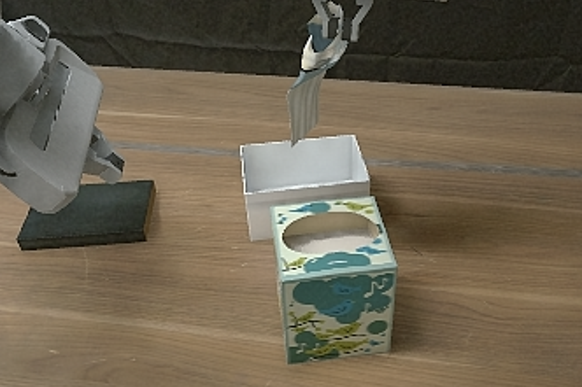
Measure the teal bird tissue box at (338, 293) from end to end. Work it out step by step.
True size ~ 16.7 cm
Opposite edges: (329, 199), (345, 356)
Size in the image = sqrt((345 - 329)**2 + (356 - 199)**2) = 158 px
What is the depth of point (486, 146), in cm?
94.5
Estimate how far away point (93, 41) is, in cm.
115.2
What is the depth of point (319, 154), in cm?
84.3
